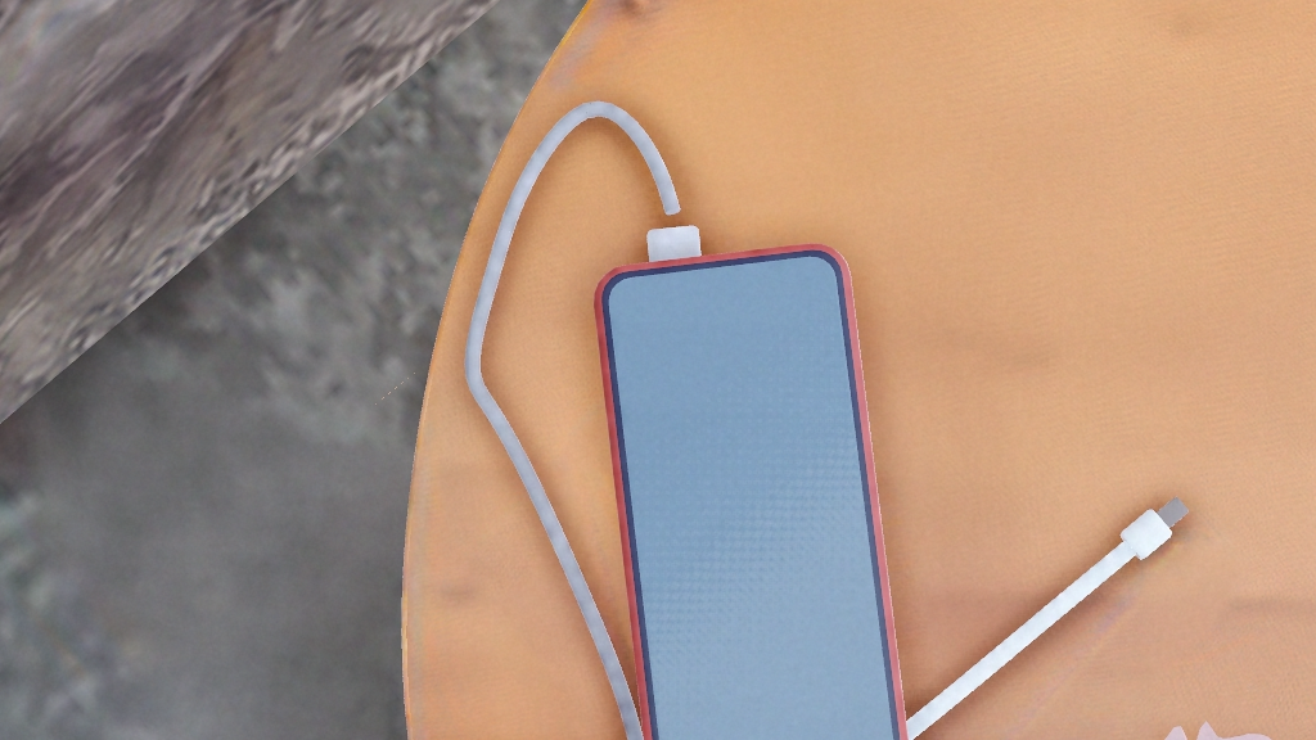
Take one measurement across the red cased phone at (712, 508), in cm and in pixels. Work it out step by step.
Real size ≈ 7.8 cm
Opposite edges: (618, 519), (877, 489)
Size in pixels = sqrt((877 - 618)^2 + (519 - 489)^2) = 261 px
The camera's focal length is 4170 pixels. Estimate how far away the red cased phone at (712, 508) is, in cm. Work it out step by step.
Distance from the camera = focal length * real size / size in pixels = 4170 * 7.8 / 261 = 124.6 cm
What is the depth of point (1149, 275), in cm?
129.2
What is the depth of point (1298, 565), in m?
1.278
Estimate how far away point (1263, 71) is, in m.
1.301
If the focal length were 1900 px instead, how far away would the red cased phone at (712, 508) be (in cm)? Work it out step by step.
Distance from the camera = focal length * real size / size in pixels = 1900 * 7.8 / 261 = 56.8 cm
